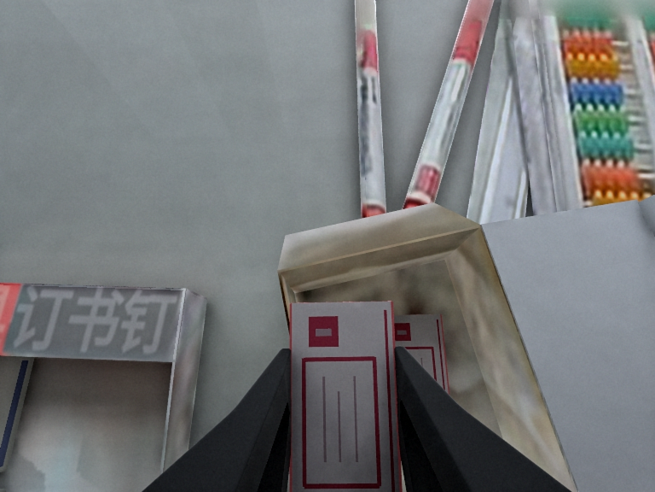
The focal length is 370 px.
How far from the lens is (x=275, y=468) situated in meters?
0.090

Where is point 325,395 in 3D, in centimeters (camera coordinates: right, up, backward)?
(-0.1, -4.1, -10.2)

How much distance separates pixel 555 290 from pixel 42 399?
0.247 meters

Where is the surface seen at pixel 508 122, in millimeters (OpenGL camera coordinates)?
(110, 75, -226)

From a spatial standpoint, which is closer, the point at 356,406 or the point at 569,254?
the point at 356,406

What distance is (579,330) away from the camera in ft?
0.474

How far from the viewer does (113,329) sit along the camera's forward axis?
0.553 ft

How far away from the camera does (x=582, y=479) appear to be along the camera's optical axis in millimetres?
126

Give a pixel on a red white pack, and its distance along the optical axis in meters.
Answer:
[338,422], 0.101 meters

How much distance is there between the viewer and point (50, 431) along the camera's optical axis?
0.603ft

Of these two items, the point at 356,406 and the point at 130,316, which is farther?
the point at 130,316

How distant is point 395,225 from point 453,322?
73mm

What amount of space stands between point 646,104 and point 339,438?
0.244 meters

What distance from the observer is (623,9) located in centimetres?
22.7

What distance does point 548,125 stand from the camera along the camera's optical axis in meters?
0.200

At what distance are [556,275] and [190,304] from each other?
6.41 inches

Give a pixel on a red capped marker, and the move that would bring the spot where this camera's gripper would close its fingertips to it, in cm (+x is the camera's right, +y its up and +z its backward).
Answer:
(446, 110), offset (6.4, 11.3, -10.4)

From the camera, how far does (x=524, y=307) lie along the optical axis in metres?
0.143

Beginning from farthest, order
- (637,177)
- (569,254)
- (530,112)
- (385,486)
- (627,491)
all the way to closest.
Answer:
(530,112) → (637,177) → (569,254) → (627,491) → (385,486)
